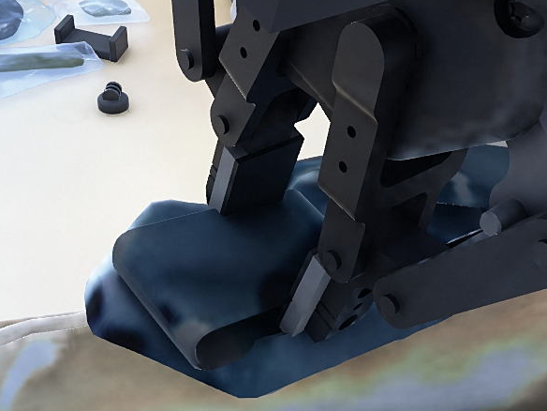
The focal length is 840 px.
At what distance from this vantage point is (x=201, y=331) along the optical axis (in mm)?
199

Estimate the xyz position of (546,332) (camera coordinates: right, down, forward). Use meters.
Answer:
(0.118, 0.055, 0.354)

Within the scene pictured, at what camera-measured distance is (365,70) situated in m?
0.15

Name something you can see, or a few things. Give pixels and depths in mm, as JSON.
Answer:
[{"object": "black rectangular phone clamp", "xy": [120, 41], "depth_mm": 812}]

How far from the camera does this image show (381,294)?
183 mm

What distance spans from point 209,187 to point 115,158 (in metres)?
0.46

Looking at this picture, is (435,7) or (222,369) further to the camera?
(222,369)

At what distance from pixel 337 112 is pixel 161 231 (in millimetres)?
72

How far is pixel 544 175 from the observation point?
14.5cm

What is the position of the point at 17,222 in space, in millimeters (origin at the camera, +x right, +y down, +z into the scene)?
(-184, 13, 616)

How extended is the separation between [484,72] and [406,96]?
0.066ft

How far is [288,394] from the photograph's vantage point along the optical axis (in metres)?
0.34

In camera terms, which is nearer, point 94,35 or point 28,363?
point 28,363

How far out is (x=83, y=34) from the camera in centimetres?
83.6

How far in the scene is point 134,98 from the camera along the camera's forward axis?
0.76 metres

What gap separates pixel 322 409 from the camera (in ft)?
1.15

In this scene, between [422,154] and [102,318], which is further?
[102,318]
